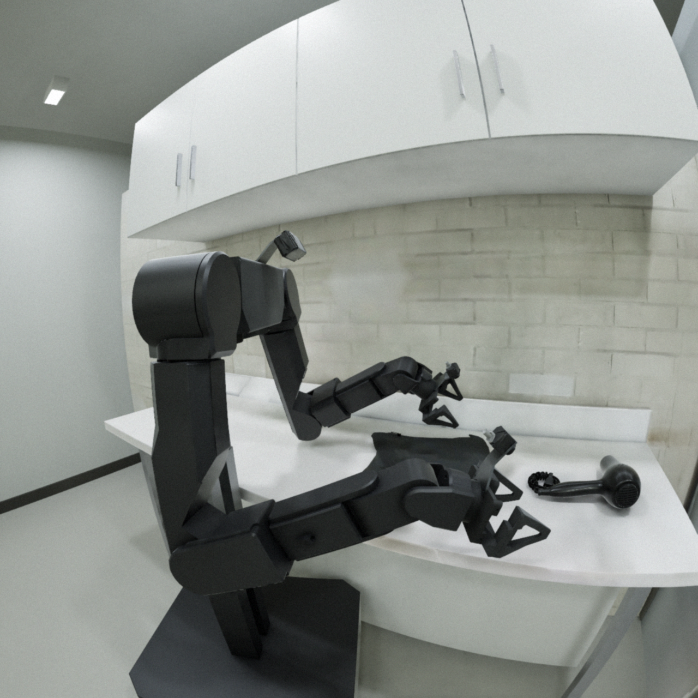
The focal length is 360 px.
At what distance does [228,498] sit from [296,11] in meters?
1.866

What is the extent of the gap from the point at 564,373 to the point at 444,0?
3.394 ft

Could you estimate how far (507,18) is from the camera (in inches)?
18.67

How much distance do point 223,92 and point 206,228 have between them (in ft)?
1.783

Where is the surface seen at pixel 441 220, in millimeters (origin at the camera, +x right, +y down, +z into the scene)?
(284, -395, 1037)

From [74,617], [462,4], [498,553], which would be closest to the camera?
[498,553]

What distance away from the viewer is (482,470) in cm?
41.9

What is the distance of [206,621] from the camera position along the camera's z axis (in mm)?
823

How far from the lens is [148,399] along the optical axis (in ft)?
6.814

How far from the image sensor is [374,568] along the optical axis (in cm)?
102.4

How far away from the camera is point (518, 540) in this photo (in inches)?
14.39

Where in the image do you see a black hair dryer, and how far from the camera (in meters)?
(623, 489), 0.509 meters

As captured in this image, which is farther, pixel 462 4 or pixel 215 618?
pixel 215 618

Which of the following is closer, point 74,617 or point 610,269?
point 610,269

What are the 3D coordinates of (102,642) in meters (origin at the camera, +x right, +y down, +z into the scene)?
(-0.932, 1.109, 0.805)

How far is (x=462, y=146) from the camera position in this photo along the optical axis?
2.012 ft

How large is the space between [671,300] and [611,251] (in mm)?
232

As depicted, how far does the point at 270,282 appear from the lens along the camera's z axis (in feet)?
2.148
